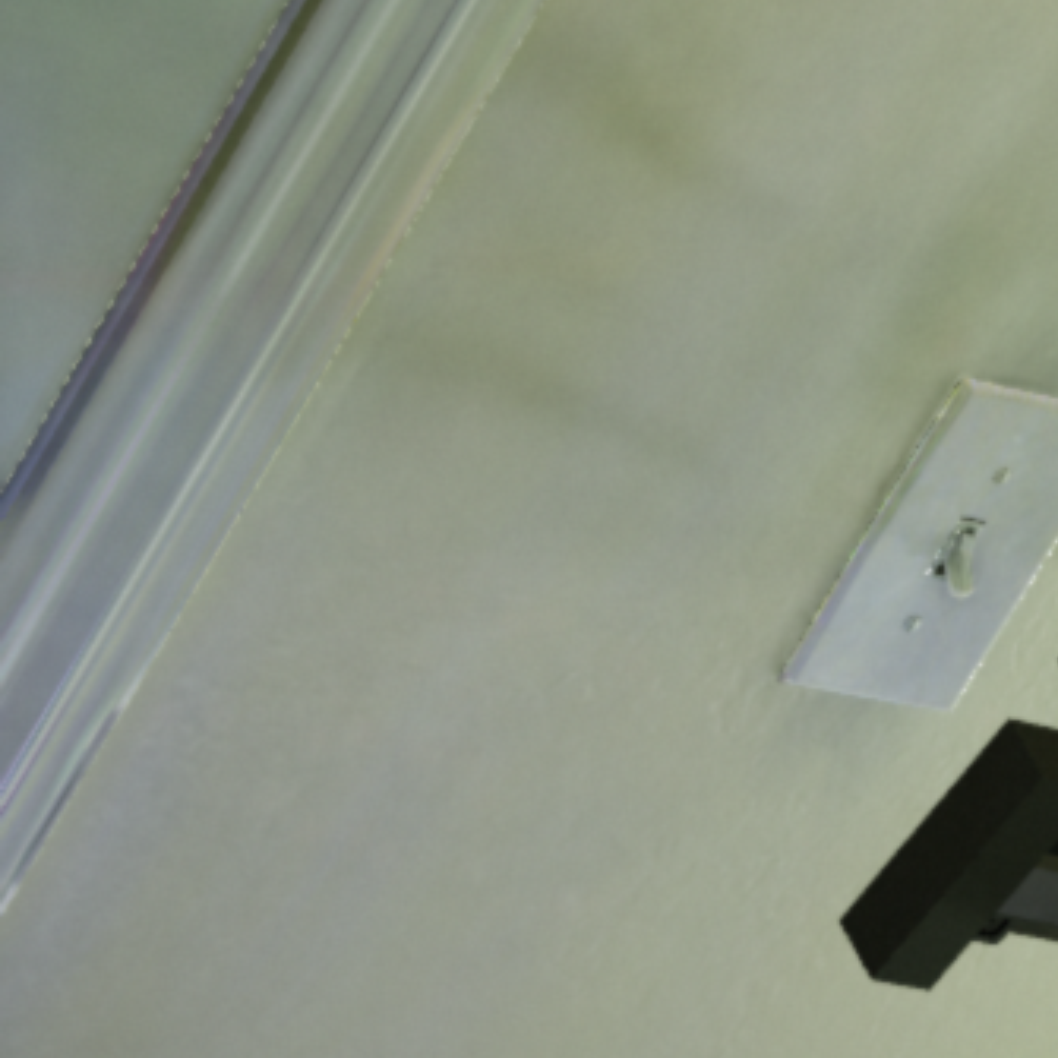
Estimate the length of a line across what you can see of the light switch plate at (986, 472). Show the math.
Real span ~ 12.3 cm
Edges: (860, 697), (1048, 396)
Span in pixels = sqrt((1048 - 860)**2 + (697 - 396)**2) = 355 px
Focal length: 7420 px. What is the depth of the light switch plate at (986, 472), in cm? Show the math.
Distance from the camera = focal length * real span / span in pixels = 7420 * 12.3 / 355 = 257.1 cm
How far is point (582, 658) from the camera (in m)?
2.390
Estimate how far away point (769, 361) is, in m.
2.350
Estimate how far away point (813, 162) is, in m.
2.305
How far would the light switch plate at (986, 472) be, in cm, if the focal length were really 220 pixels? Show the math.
Distance from the camera = focal length * real span / span in pixels = 220 * 12.3 / 355 = 7.6 cm
